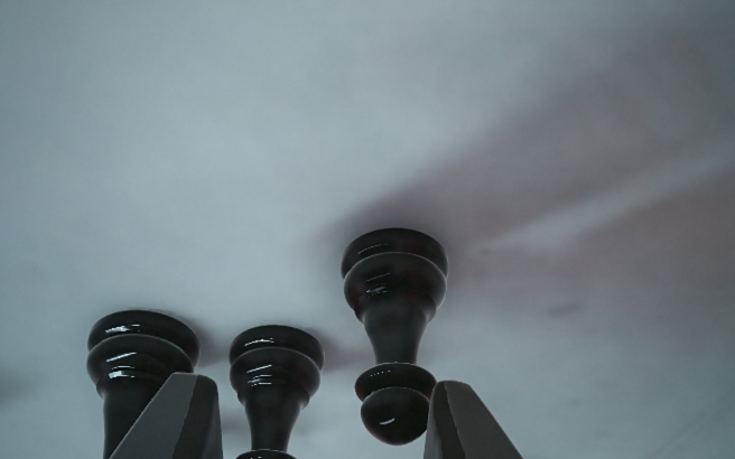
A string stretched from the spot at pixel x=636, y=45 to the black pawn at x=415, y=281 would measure 34 millimetres.
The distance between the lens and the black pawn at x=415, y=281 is 112 millimetres.
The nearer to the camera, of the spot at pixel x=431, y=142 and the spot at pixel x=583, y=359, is the spot at pixel x=431, y=142.
